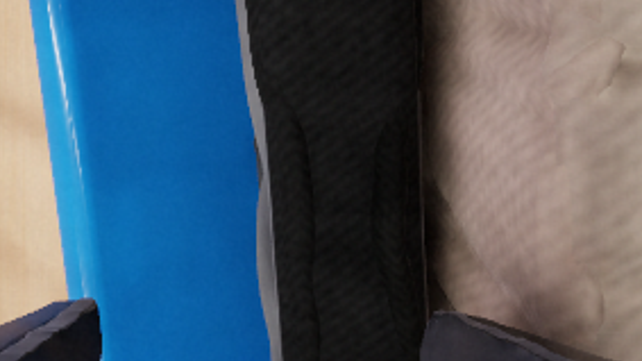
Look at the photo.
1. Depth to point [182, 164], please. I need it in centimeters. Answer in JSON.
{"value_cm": 30.2}
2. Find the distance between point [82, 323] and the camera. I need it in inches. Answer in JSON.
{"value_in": 4.2}
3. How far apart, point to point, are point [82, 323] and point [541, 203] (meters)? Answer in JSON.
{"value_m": 0.061}
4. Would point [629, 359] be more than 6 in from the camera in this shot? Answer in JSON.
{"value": false}
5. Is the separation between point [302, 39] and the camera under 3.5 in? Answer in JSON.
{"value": false}
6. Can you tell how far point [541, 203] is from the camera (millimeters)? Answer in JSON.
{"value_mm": 101}
